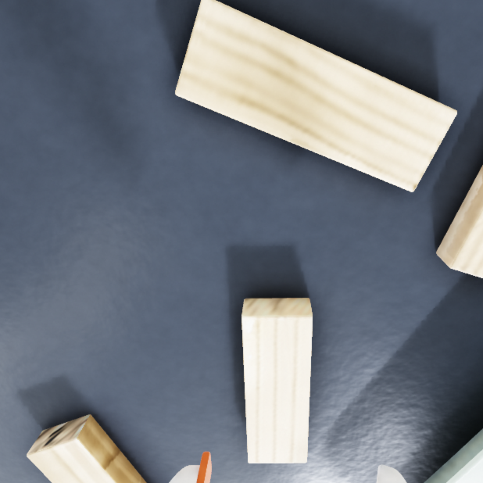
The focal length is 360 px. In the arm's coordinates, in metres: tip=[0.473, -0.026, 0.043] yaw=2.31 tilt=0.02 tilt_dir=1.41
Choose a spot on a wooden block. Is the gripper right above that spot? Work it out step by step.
Wooden block: at (285, 320)
Going straight down, the gripper lands at: (268, 385)
Error right in the image ~ 0.005 m
Error up in the image ~ 0.025 m
Image right, in the arm's axes = (cos(yaw), sin(yaw)) = (cos(2.31), sin(2.31)) = (-0.674, 0.739)
Image up, in the arm's axes = (-sin(yaw), cos(yaw)) = (-0.739, -0.674)
Move = error right * image right + error up * image up = 0.005 * (-0.674, 0.739) + 0.025 * (-0.739, -0.674) = (-0.022, -0.013) m
Goal = tip + move = (0.473, -0.026) + (-0.022, -0.013) = (0.451, -0.039) m
Length of the move = sqrt((-0.022)**2 + (-0.013)**2) = 0.026 m
Lined up (within 0.02 m)? 0.026 >= 0.02, so no
